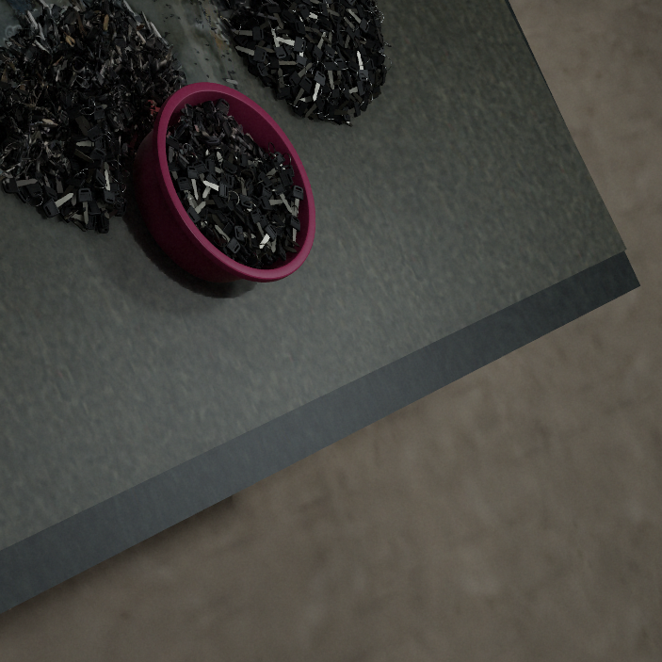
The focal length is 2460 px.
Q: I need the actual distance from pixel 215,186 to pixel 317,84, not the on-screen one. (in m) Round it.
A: About 0.4 m.
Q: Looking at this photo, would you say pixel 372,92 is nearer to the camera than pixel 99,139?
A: No.
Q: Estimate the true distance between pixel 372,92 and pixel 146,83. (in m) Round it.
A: About 0.6 m.
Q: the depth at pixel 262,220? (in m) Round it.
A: About 3.8 m.
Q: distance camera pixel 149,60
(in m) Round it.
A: About 3.8 m.
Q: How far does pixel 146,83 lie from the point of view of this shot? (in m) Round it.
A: About 3.8 m.
